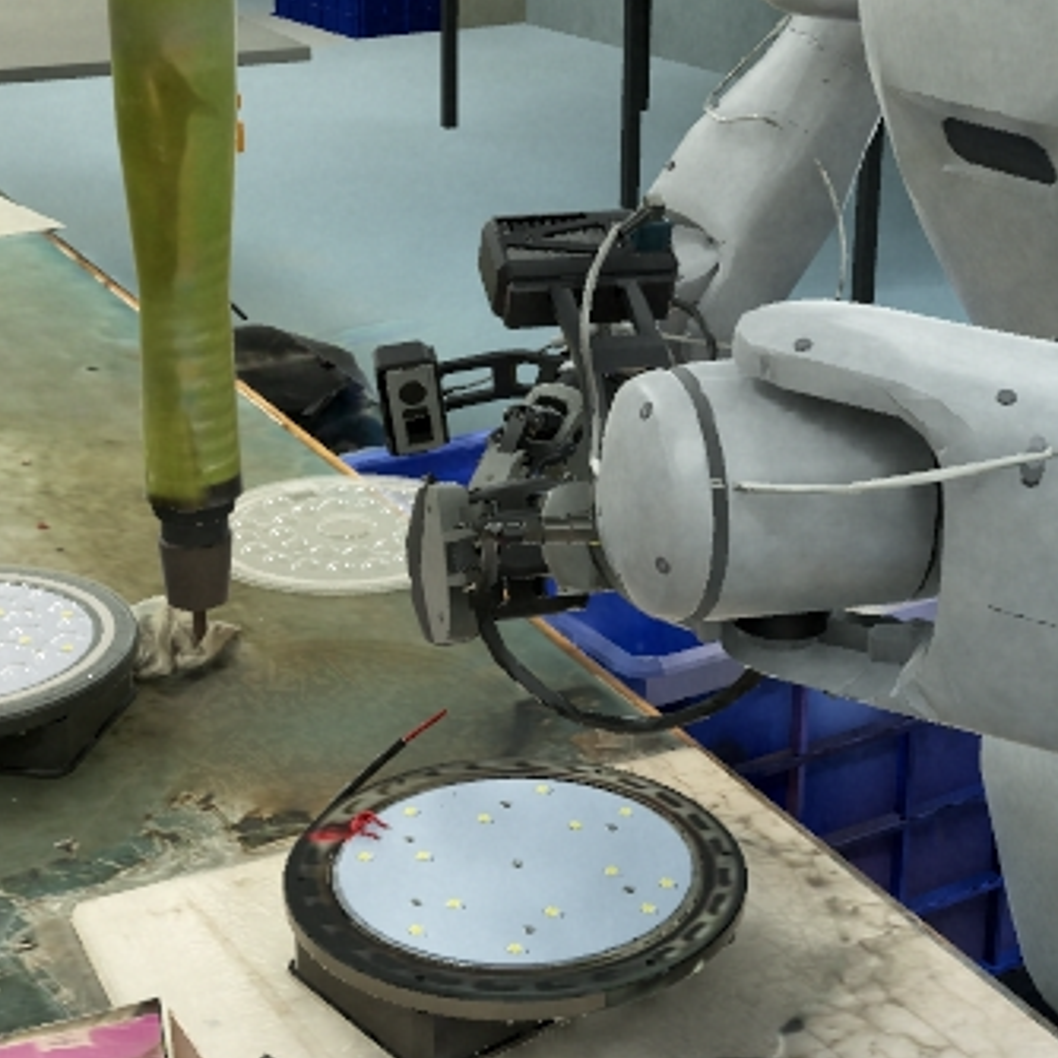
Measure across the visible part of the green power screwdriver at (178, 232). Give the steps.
True size: about 3.5 cm
Edges: (130, 235), (234, 230)
Size in the image = sqrt((234 - 130)^2 + (235 - 230)^2) = 104 px
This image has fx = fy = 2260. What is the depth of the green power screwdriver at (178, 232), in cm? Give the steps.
Distance = focal length * true size / size in the image = 2260 * 3.5 / 104 = 76.1 cm
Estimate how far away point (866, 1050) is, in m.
0.95
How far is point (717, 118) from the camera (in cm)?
142.5
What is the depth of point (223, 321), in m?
0.80
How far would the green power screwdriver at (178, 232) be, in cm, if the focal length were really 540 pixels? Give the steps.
Distance = focal length * true size / size in the image = 540 * 3.5 / 104 = 18.2 cm
